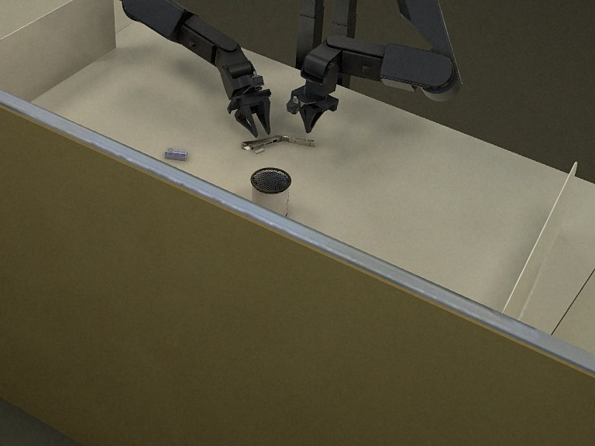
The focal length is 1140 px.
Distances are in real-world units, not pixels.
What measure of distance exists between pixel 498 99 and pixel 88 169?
7.856ft

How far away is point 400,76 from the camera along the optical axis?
2639 millimetres

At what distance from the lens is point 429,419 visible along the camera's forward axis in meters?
2.19

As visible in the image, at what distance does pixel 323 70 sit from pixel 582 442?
3.605 feet

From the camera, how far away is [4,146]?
2.48 meters

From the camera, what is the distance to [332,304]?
85.36 inches

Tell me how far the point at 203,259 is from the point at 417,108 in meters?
2.17

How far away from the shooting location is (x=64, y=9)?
2866 mm

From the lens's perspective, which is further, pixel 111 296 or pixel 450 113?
pixel 450 113

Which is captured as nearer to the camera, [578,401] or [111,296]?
[578,401]

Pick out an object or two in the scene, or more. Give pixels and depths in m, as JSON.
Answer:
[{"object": "silver stapler", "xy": [310, 143], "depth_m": 2.803}]

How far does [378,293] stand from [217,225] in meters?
0.36

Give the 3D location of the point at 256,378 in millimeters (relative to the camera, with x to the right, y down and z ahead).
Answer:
(-88, 330, 2427)

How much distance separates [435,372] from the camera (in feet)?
6.93

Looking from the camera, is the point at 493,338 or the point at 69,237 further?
the point at 69,237

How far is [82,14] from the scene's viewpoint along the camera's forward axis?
293.3cm

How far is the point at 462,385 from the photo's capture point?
6.860 feet

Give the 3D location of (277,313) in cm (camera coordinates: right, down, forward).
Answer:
(-3.9, 17.9, 227.2)
